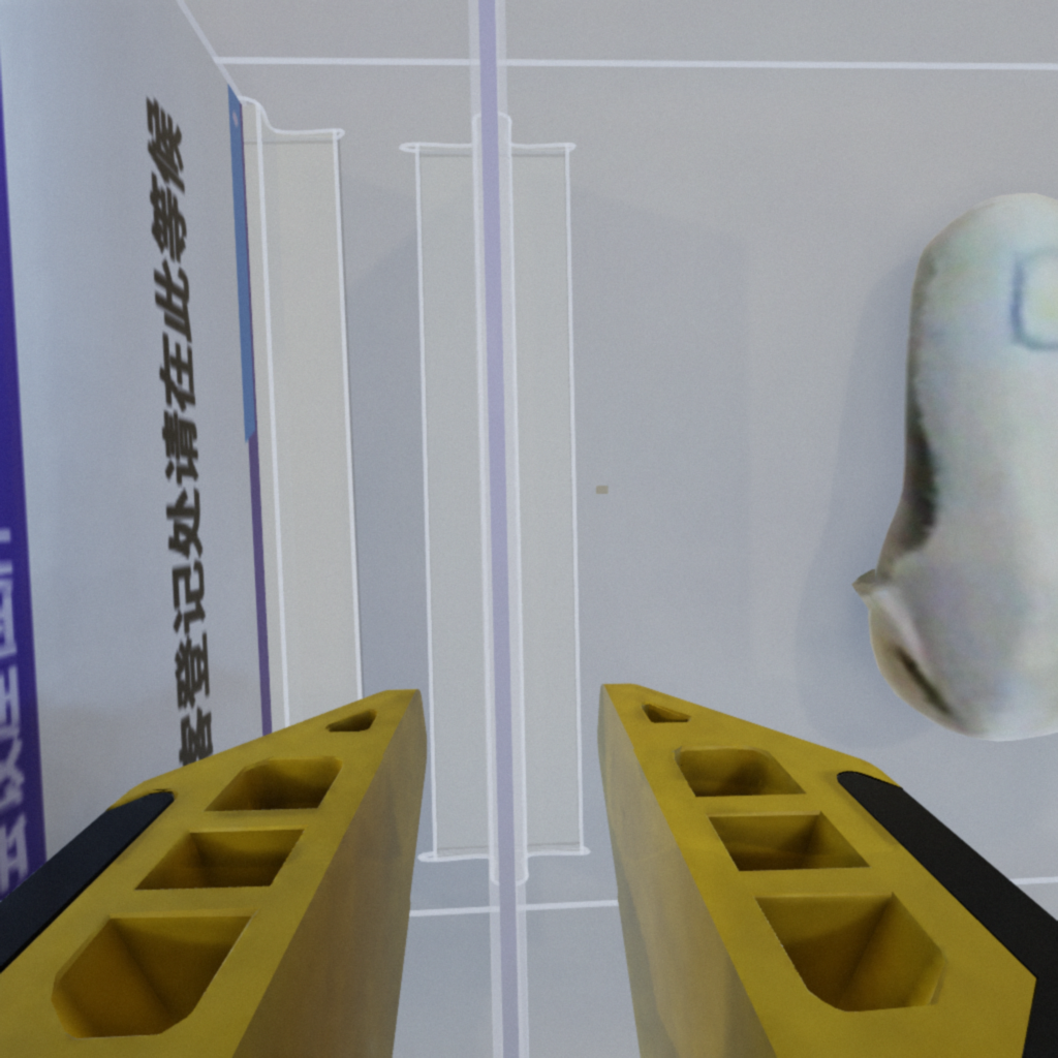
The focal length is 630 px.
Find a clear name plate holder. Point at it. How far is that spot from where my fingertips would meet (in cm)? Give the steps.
Where the fingertips would meet: at (511, 714), depth ~ 9.6 cm
Clear name plate holder: at (533, 805), depth ~ 18.0 cm
Forward = object depth - fingertip depth = 18.0 - 9.6 = 8.4 cm
Right of the fingertips ~ 0.4 cm
Down from the fingertips ~ 5.1 cm
Total distance = sqrt(forward**2 + right**2 + down**2) = sqrt(8.4**2 + 0.4**2 + 5.1**2) = 9.8 cm
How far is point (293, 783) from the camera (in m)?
0.073
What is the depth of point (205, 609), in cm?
13.0
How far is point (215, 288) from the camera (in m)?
0.141
